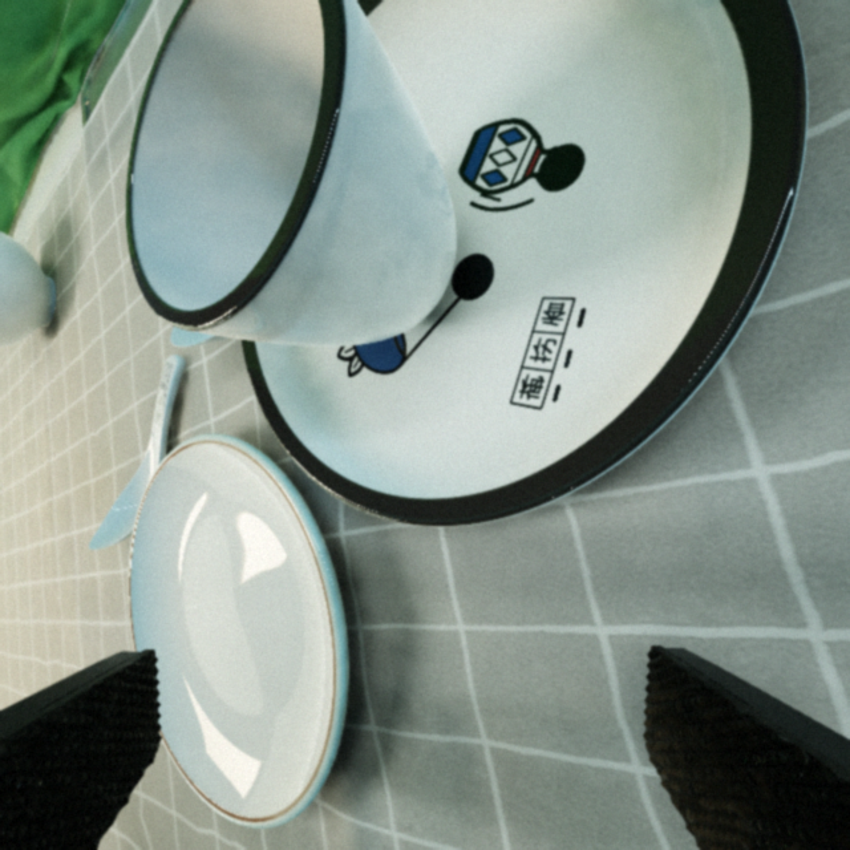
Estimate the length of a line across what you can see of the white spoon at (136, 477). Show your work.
Real span ≈ 12.7 cm
Edge pixels: (108, 546), (185, 360)
Span in the image = √((185 − 108)² + (546 − 360)²) = 201 px
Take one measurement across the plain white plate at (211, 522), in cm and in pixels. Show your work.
Real span ≈ 17.4 cm
Edge pixels: (182, 442), (297, 815)
Span in the image = √((297 − 182)² + (815 − 442)²) = 390 px
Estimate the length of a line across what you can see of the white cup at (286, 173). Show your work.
Real span ≈ 8.0 cm
Edge pixels: (127, 173), (443, 173)
Span in the image = 443 − 127 = 316 px
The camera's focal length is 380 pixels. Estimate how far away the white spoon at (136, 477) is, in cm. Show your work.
Distance = focal length × real span ÷ span in the image = 380 × 12.7 ÷ 201 = 24.0 cm
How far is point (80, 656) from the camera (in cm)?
32.3
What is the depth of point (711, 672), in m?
0.061
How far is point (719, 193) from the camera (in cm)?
8.7
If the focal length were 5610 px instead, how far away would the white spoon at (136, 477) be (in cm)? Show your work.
Distance = focal length × real span ÷ span in the image = 5610 × 12.7 ÷ 201 = 354.5 cm
